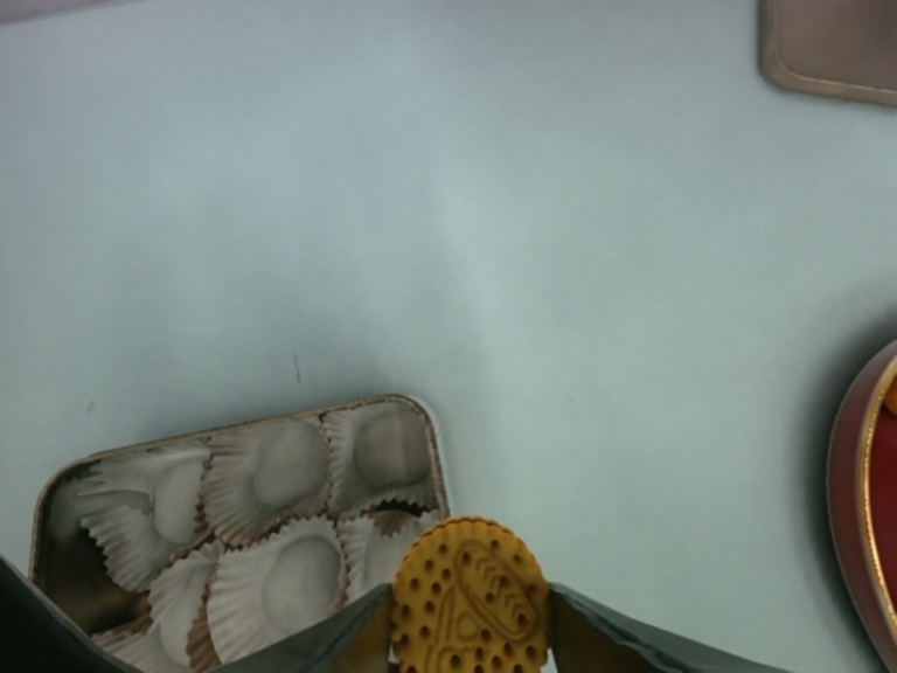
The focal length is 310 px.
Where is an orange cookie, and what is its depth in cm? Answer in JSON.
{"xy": [475, 599], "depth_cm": 8.9}
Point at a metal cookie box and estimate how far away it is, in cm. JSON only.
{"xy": [51, 563], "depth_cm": 14.4}
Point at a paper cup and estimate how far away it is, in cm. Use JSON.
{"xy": [138, 546], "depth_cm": 17.8}
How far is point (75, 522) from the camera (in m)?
0.155
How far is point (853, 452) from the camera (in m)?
0.177
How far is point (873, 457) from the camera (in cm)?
19.2
